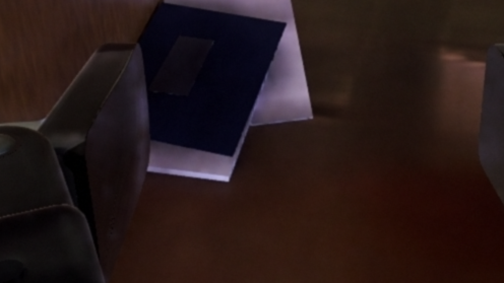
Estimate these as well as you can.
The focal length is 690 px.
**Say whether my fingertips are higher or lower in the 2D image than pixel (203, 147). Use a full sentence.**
The fingertips are higher in the 2D image.

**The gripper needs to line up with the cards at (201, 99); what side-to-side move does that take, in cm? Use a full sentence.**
Measured sideways from the fingers, the position of the cards is 3.3 cm left.

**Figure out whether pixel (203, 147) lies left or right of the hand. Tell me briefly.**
Pixel (203, 147) lies to the gripper's left.

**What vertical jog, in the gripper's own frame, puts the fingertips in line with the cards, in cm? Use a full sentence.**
In the end effector frame, the vertical misalignment between the approach axis and the cards is 5.1 cm down.

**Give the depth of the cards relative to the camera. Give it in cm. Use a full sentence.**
As far as I can tell, the cards are 24.8 cm from the camera.

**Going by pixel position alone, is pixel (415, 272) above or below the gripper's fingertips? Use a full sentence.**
Pixel (415, 272) appears below the gripper's fingertips in the picture.

